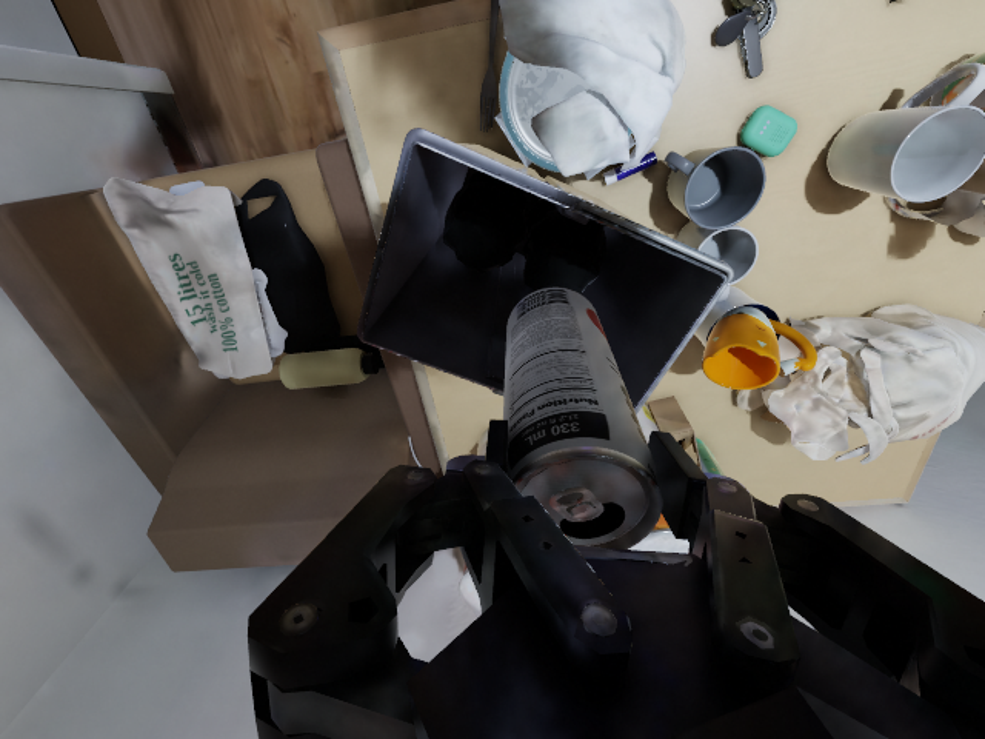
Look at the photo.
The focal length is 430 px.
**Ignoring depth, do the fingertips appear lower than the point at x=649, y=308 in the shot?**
yes

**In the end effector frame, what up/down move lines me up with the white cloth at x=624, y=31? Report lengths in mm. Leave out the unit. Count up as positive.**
274

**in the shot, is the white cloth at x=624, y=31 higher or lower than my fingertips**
higher

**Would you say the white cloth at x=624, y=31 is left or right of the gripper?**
right

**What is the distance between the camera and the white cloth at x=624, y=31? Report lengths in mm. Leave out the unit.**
408

